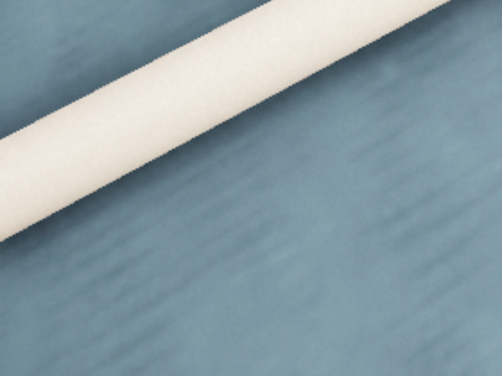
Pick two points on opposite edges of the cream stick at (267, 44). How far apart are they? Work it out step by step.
Physical size ≈ 1.1 cm
Endpoints: (250, 12), (289, 85)
Apparent size = √((289 − 250)² + (85 − 12)²) = 83 px
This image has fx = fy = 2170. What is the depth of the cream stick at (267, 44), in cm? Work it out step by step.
Distance from the camera = focal length × physical size ÷ apparent size = 2170 × 1.1 ÷ 83 = 28.8 cm
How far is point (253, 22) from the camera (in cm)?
27.9
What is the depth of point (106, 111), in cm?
26.8
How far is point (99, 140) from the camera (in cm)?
26.6
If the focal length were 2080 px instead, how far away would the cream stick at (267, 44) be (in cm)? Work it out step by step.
Distance from the camera = focal length × physical size ÷ apparent size = 2080 × 1.1 ÷ 83 = 27.6 cm
